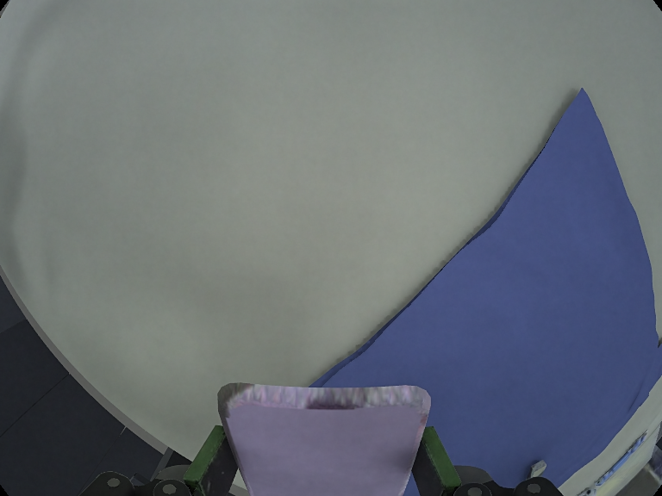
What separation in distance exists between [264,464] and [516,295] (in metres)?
0.203

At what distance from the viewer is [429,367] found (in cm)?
19.2

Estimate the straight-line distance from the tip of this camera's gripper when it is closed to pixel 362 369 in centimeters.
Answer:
9.2

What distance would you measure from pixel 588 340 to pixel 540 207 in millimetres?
172

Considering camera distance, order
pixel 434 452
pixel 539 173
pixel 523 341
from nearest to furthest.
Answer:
pixel 434 452
pixel 539 173
pixel 523 341

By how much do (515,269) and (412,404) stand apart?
5.99 inches

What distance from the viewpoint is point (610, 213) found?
16.8cm

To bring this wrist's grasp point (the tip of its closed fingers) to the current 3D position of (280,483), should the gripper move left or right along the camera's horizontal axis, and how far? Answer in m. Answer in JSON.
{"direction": "left", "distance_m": 0.019}

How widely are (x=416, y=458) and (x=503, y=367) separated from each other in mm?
158

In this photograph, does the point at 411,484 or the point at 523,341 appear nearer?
the point at 523,341

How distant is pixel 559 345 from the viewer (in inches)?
7.58

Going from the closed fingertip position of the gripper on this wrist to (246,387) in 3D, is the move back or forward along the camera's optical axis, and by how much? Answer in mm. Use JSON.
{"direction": "back", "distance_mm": 21}

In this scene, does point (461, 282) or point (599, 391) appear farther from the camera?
point (599, 391)

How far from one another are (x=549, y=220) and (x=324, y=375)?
0.209 metres

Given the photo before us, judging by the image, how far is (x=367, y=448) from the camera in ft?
0.276

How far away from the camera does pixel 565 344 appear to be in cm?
19.3

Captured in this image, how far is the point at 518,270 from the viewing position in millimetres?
178

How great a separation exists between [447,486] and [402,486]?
1.78 inches

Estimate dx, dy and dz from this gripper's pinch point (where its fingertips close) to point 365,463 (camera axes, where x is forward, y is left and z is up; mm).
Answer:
(-18, -17, 0)

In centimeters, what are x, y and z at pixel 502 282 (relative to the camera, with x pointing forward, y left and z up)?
(18.1, -12.7, -2.6)

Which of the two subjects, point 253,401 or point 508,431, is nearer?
point 253,401

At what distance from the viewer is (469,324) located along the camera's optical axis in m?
0.185

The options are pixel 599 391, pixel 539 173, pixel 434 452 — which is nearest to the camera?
pixel 434 452

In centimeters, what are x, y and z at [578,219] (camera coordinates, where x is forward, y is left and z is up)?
(16.8, -20.5, 2.4)

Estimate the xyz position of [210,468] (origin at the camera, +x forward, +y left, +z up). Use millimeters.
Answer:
(68, 41, -75)

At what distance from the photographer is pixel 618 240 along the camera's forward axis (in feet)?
0.569

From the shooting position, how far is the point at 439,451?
77mm
